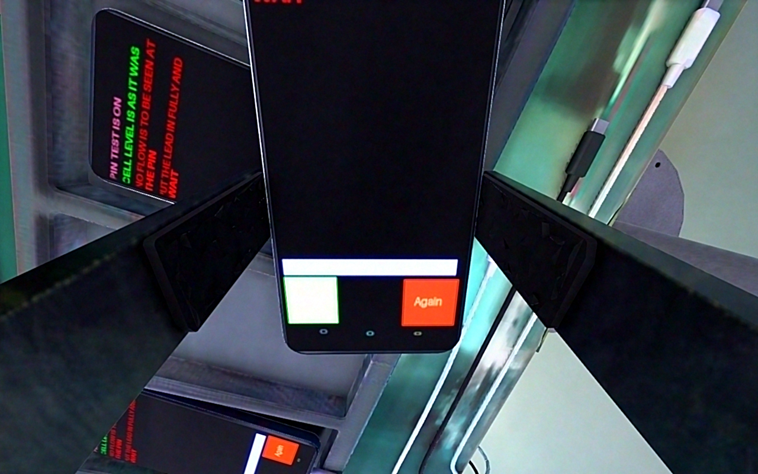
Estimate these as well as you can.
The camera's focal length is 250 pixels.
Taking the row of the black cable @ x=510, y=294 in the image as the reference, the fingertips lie above it.
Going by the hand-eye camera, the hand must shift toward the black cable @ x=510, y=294 down.
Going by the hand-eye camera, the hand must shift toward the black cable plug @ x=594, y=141 up.
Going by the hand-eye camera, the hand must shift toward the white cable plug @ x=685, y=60 up.
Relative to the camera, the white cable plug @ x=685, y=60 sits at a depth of 12.2 centimeters.
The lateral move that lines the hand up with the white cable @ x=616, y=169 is 13.6 centimeters right.
